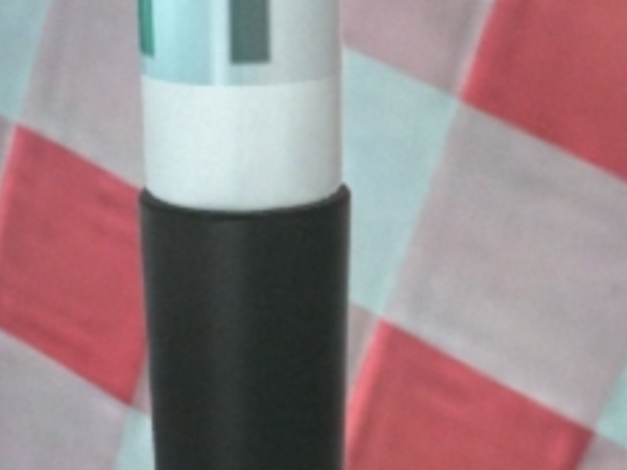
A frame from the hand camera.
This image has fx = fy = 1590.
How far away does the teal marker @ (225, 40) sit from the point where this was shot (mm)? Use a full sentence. The photo places the teal marker @ (225, 40) at a depth of 110 mm.
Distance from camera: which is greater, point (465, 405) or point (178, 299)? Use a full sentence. Between point (465, 405) and point (178, 299), the more distant from the lens is point (465, 405).
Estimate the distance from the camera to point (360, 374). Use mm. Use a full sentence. Relative to the camera, point (360, 374) sits at a depth of 276 mm.
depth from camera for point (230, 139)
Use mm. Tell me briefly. The range from the camera to point (230, 139) is 112 mm.
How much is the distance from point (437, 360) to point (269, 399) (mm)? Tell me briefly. As the crow flies, point (437, 360) to point (269, 399) is 152 mm.
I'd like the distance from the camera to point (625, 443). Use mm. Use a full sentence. Seen from the camera, point (625, 443) lies at a depth of 255 mm.
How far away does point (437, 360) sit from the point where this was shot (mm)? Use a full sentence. As far as I can tell, point (437, 360) is 268 mm from the camera.
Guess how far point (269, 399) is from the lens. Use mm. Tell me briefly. The z-distance from the camera to point (269, 399) is 118 mm.
